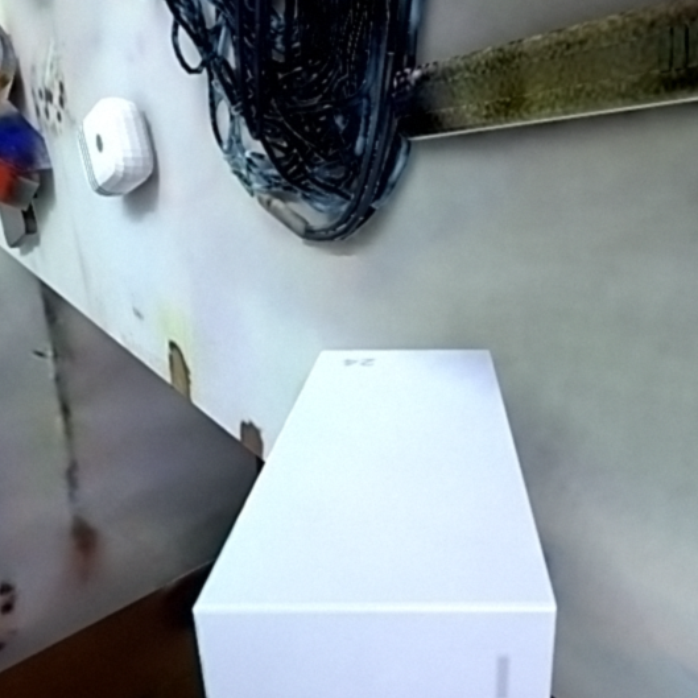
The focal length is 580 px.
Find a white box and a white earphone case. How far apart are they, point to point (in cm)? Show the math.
White box: at (375, 599), depth ≈ 7.2 cm
White earphone case: at (106, 145), depth ≈ 30.5 cm
Offset across the image ≈ 20.6 cm
Depth offset = 30.5 - 7.2 = 23.3 cm
Distance = √(offset across the image² + depth offset²) = √(20.6² + 23.3²) = 31.1 cm
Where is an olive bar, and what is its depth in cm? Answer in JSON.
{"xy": [498, 91], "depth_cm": 15.0}
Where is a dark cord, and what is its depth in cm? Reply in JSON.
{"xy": [292, 223], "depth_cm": 23.0}
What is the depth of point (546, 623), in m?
0.072
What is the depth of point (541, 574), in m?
0.076
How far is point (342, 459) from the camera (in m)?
0.103
